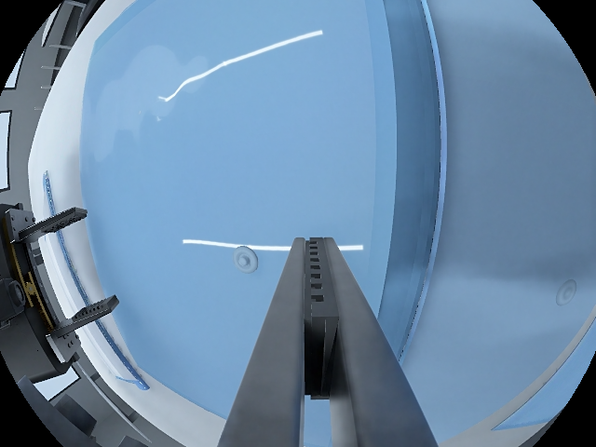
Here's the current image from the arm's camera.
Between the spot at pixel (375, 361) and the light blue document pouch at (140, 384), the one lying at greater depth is the light blue document pouch at (140, 384).
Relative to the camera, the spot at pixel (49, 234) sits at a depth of 19.0 centimeters.
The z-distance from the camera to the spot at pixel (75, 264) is 17.4 centimeters.
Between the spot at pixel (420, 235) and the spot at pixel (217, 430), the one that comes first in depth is the spot at pixel (420, 235).
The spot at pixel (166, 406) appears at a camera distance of 19.5 centimeters.
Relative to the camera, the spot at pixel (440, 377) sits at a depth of 6.4 centimeters.
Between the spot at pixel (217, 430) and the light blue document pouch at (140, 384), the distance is 11.6 centimeters.
